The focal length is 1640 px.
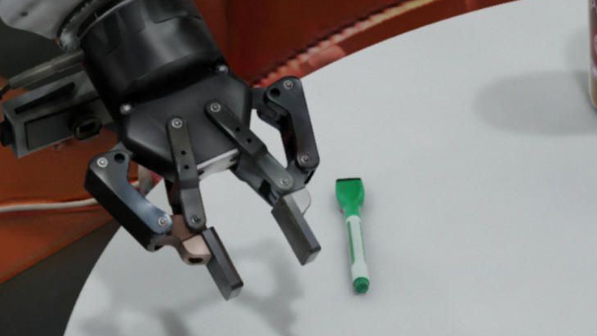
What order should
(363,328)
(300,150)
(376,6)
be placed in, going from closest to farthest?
(300,150), (363,328), (376,6)

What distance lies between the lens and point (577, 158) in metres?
1.151

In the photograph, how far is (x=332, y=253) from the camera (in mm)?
1086

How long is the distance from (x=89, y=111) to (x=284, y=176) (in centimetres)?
14.9

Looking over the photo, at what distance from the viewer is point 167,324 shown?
1.039 metres

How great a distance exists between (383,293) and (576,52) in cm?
33.1

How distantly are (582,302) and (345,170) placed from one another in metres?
0.227

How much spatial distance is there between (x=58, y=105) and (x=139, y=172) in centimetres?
49.5

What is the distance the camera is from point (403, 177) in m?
1.154

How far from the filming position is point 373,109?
1.237 m

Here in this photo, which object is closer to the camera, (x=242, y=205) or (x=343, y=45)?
(x=242, y=205)

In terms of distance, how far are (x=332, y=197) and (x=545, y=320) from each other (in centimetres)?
20.3

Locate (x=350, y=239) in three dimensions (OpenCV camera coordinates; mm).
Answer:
(34, 47, 1079)

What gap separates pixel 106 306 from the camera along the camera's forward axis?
1063 millimetres

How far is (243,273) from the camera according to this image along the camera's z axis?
3.535ft

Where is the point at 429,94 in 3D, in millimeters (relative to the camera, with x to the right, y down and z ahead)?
(99, -56, 1248)

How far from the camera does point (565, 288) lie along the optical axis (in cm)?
102.6

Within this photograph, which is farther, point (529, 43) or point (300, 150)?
point (529, 43)

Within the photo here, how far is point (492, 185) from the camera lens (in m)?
1.133

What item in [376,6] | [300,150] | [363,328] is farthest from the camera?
[376,6]

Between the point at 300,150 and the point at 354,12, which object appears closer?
the point at 300,150

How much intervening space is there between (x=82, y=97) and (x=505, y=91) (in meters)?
0.372

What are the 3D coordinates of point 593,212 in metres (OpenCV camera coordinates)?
(0.197, 0.029, 1.093)
